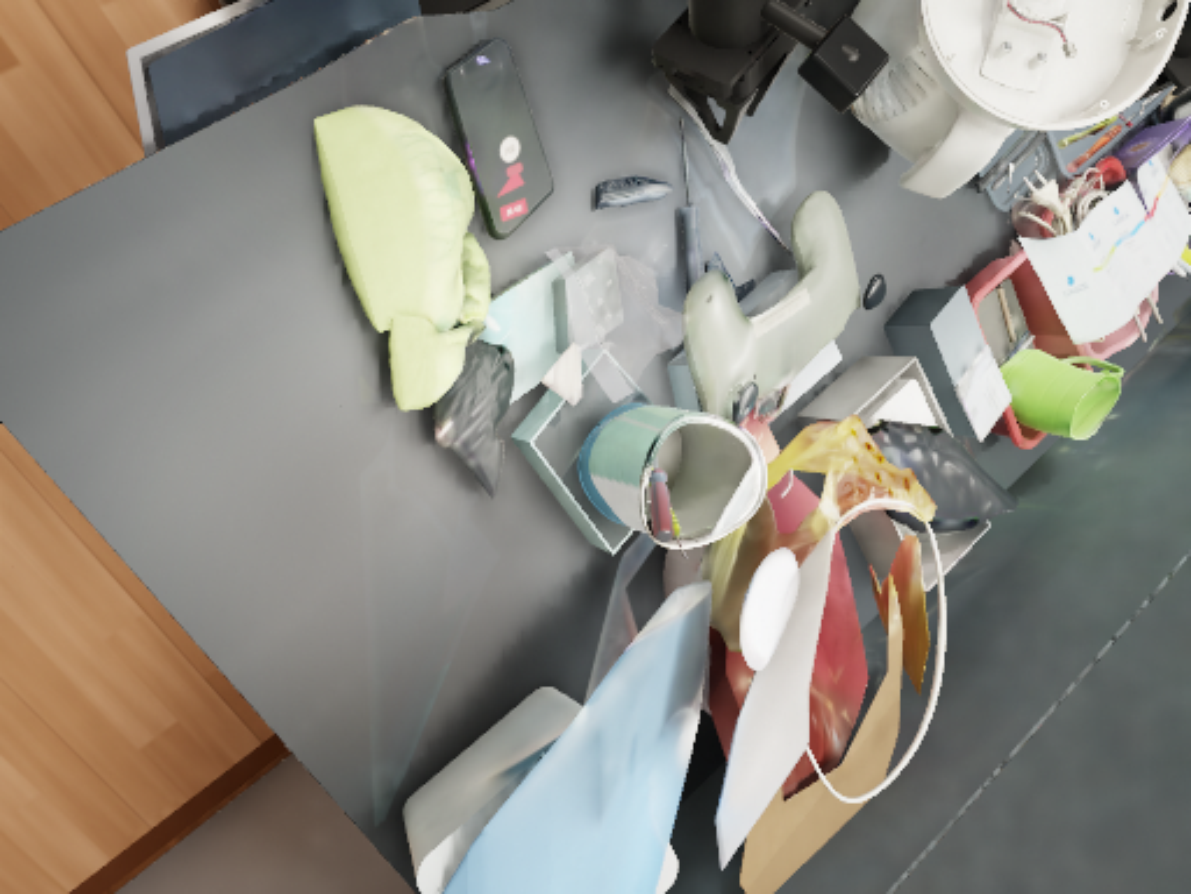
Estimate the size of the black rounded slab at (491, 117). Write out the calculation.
Physical size ≈ 11.9 cm
Opposite edges: (471, 53), (524, 220)
Size in the image = √((524 - 471)² + (220 - 53)²) = 175 px
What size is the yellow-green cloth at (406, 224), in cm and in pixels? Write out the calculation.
Physical size ≈ 19.5 cm
Opposite edges: (377, 107), (447, 388)
Size in the image = √((447 - 377)² + (388 - 107)²) = 290 px
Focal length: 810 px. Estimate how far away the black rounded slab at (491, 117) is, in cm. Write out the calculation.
Distance = focal length × physical size / size in the image = 810 × 11.9 / 175 = 55.1 cm
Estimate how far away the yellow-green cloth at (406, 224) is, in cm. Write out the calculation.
Distance = focal length × physical size / size in the image = 810 × 19.5 / 290 = 54.5 cm
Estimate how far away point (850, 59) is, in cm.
51.2
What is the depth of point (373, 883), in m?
0.890
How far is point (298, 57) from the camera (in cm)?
58.6
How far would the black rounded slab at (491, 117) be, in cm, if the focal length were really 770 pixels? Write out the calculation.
Distance = focal length × physical size / size in the image = 770 × 11.9 / 175 = 52.4 cm
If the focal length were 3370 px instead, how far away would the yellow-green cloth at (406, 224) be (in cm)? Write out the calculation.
Distance = focal length × physical size / size in the image = 3370 × 19.5 / 290 = 226.6 cm
